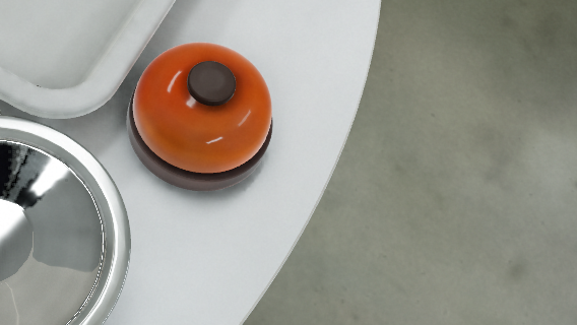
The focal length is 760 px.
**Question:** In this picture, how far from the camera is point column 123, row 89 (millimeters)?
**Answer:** It's roughly 374 mm from the lens.

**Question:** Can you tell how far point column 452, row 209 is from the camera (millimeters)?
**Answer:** Close to 1248 mm.

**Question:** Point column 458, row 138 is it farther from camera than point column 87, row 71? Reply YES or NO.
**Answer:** YES

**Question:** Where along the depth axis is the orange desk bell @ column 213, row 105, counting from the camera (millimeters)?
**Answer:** 335 mm or so.

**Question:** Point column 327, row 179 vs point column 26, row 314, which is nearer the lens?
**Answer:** Point column 26, row 314 is in front.

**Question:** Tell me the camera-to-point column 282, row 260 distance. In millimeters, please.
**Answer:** About 359 mm from the camera.

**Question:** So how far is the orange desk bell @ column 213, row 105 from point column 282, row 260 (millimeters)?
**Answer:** My estimate is 81 mm.

